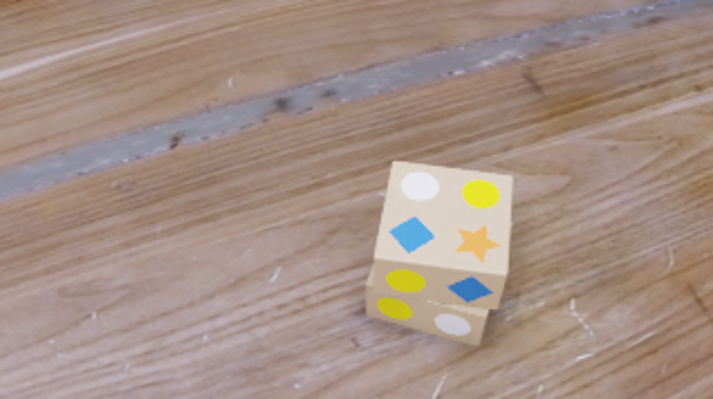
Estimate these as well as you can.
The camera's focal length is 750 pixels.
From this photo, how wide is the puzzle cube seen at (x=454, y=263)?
Somewhere near 5.0 cm.

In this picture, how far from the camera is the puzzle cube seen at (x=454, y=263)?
The camera is 27.0 cm from the puzzle cube seen at (x=454, y=263).

